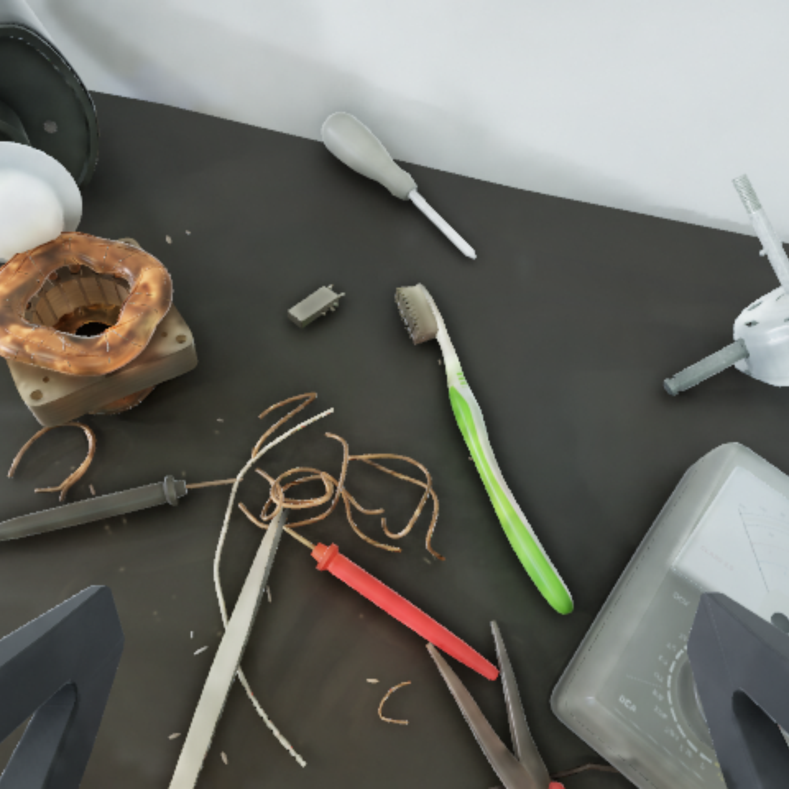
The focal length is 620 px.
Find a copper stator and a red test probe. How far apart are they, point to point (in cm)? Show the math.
Copper stator: pixel (142, 304), depth ≈ 28.0 cm
Red test probe: pixel (337, 569), depth ≈ 27.4 cm
Difference across the image ≈ 14.8 cm
Depth difference = 28.0 - 27.4 = 0.6 cm
Straight-line distance = √(difference across the image² + depth difference²) = √(14.8² + 0.6²) = 14.8 cm
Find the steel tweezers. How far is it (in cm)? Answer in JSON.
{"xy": [188, 758], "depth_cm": 23.5}
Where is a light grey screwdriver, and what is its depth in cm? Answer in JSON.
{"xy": [382, 170], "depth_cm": 39.9}
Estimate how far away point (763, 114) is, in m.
0.39
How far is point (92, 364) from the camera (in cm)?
26.3
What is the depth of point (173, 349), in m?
0.29
